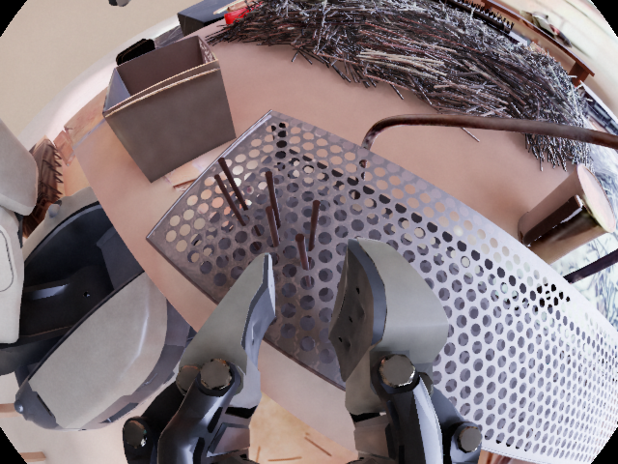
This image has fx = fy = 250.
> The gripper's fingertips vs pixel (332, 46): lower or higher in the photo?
The gripper's fingertips are lower in the photo.
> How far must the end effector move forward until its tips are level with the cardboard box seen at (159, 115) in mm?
168 millimeters in the pointing direction.
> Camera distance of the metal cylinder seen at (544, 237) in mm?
Maybe 192 millimeters.
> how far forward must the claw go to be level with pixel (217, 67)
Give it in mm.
Pixel (217, 67) is 197 millimeters ahead.
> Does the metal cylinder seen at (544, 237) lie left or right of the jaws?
I'm going with right.
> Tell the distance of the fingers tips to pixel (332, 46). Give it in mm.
Around 416 millimeters to pixel (332, 46).
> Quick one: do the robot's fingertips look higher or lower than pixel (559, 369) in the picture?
The robot's fingertips are higher in the picture.
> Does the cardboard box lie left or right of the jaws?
Going by the photo, left.
